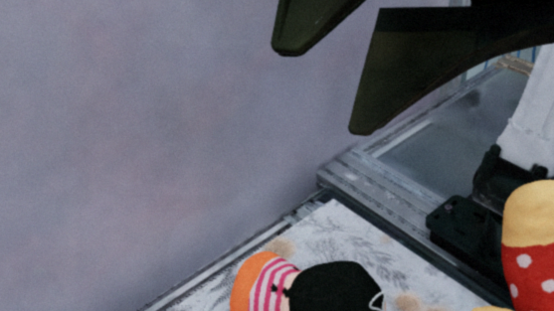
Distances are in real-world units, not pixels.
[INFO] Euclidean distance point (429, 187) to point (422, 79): 20.9 inches
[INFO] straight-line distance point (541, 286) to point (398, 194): 19.1 inches
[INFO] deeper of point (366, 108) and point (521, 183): point (521, 183)
